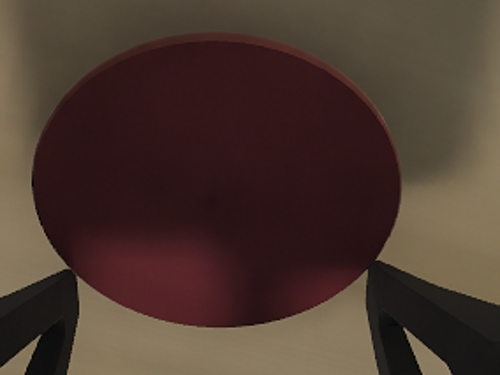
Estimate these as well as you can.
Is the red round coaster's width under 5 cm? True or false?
false
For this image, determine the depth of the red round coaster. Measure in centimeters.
Roughly 15.2 cm.
